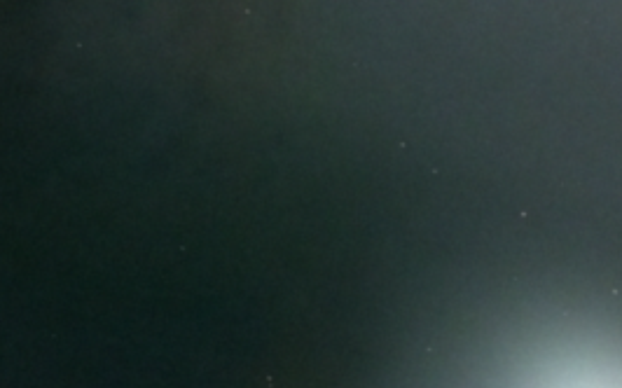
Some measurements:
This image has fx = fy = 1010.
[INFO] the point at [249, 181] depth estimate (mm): 316
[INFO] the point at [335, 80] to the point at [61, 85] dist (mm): 87
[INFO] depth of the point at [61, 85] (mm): 316
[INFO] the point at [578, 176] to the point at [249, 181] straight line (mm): 103
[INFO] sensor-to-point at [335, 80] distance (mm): 318
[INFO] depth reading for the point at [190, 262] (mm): 316
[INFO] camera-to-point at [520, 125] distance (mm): 319
